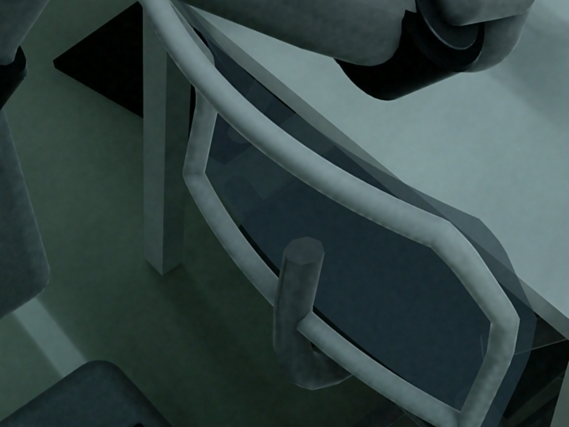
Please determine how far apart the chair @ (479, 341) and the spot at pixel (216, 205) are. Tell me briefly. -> ~0.345m
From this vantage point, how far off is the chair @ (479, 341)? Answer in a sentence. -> It's about 1.172m away.
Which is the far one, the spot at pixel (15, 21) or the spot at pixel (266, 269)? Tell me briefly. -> The spot at pixel (266, 269), by depth.
